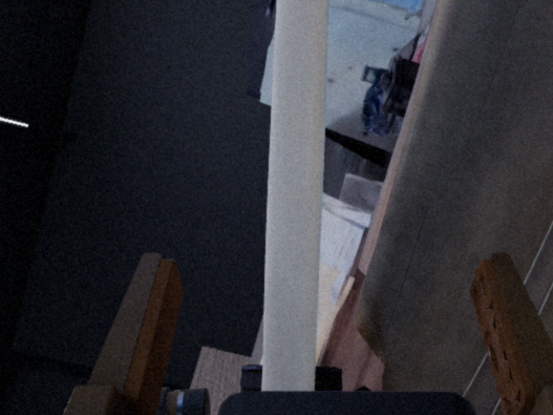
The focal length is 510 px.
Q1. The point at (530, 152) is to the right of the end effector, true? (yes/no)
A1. yes

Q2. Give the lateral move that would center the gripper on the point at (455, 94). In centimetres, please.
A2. For the point at (455, 94): 13.5 cm to the right.

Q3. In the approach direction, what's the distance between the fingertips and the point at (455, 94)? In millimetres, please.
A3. Around 369 mm to go.

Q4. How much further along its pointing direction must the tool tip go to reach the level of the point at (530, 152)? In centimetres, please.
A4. That'd be 15.6 cm.

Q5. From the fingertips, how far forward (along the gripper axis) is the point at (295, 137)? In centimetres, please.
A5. The point at (295, 137): 5.8 cm.

